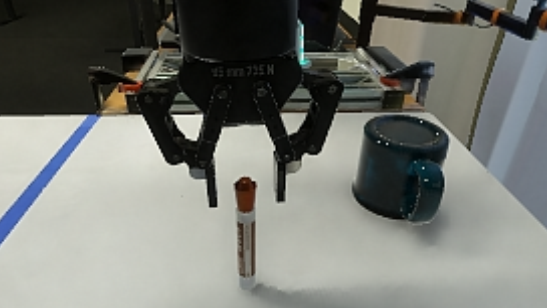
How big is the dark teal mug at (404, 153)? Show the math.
True size: about 12.9 cm
Edges: (391, 218), (412, 116)
Size in the image = sqrt((412 - 391)^2 + (218 - 116)^2) = 104 px
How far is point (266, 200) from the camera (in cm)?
47.6
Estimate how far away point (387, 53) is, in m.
0.864
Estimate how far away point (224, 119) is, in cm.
25.5
